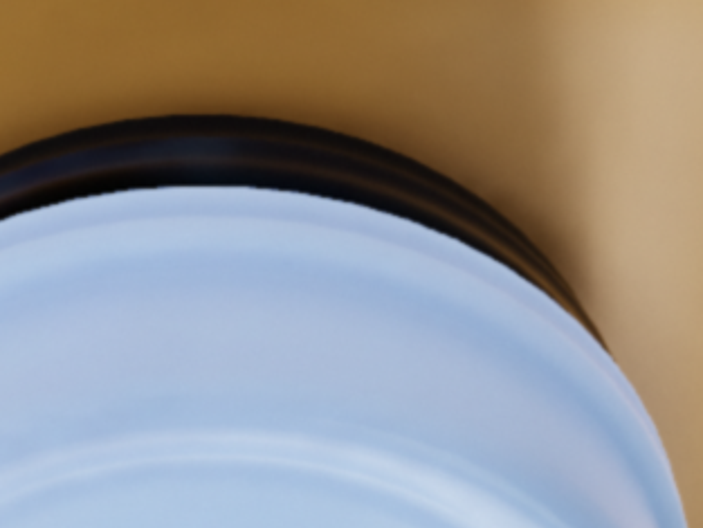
Is the point at column 149, row 290 out past 3.3 cm from the camera?

Yes

What's the depth to the point at column 122, row 484 (cm)?

7.3 cm

Can you tell how far the point at column 144, row 246 is from the camera (cm)?

7.4 cm

distance camera the point at column 591, row 423
Report lengths in cm.

8.5 cm

